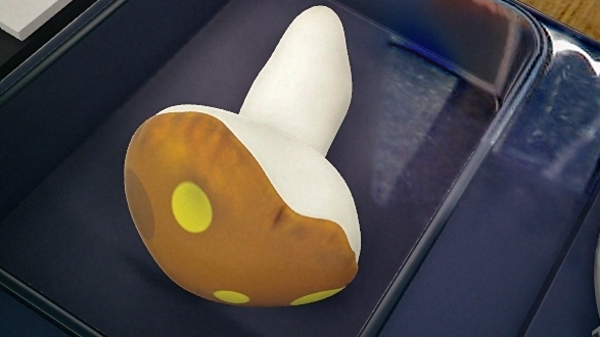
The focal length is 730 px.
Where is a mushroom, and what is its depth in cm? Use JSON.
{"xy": [197, 198], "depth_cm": 14.5}
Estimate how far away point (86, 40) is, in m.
0.178
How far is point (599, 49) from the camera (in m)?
0.201
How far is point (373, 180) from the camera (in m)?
0.203
